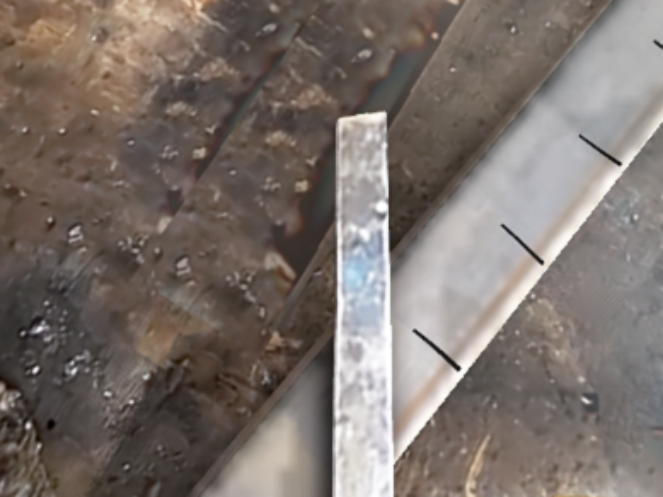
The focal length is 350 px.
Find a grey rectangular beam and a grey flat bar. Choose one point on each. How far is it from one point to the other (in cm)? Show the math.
Grey rectangular beam: pixel (525, 171), depth ≈ 14.0 cm
Grey flat bar: pixel (370, 394), depth ≈ 12.3 cm
Difference in the image plane ≈ 10.3 cm
Depth difference = 14.0 − 12.3 = 1.7 cm
Distance = √(difference in the image plane² + depth difference²) = √(10.3² + 1.7²) = 10.4 cm
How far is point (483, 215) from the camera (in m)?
0.138
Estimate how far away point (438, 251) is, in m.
0.137
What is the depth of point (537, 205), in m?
0.139
